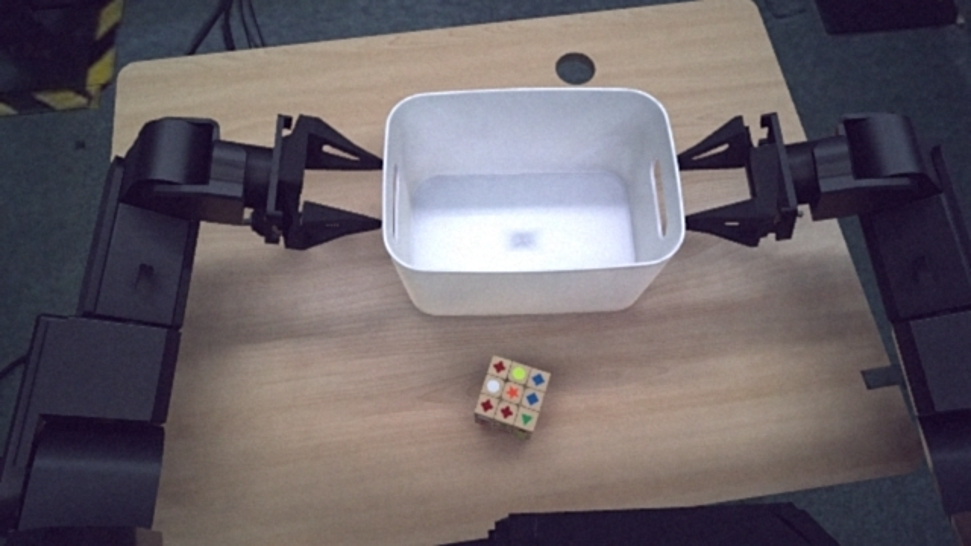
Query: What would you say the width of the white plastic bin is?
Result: 27.1 cm
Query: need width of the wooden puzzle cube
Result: 5.6 cm
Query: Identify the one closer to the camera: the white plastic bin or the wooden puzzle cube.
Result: The wooden puzzle cube
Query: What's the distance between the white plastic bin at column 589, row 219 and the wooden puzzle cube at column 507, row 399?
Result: 23.5 cm
